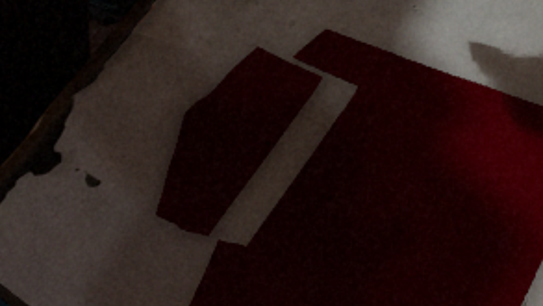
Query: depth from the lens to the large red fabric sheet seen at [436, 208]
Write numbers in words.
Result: One thousand thirty-six millimetres
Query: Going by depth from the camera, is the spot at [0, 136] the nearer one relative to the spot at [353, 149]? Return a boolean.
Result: False
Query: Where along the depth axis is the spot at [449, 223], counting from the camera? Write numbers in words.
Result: One thousand twenty-nine millimetres
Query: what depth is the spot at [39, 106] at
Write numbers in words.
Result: One thousand two hundred sixty-four millimetres
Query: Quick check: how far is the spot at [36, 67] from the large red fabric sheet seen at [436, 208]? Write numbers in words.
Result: Three hundred fifty-eight millimetres
